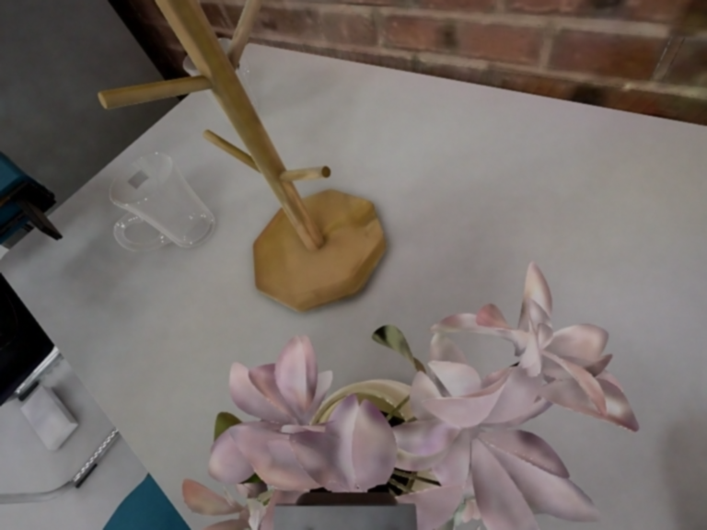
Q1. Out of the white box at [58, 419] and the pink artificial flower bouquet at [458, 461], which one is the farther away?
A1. white box

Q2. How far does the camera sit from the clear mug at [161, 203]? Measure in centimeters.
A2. 39.3

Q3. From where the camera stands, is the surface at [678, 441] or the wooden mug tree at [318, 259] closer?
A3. surface at [678, 441]

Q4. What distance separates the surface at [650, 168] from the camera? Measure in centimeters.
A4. 37.0

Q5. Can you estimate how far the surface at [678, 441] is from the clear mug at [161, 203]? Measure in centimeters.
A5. 50.6

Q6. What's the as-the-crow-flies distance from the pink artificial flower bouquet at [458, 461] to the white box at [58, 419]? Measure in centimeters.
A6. 156.7

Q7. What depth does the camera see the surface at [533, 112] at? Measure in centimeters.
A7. 44.9

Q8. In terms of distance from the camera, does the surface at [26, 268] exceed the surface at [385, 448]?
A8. yes

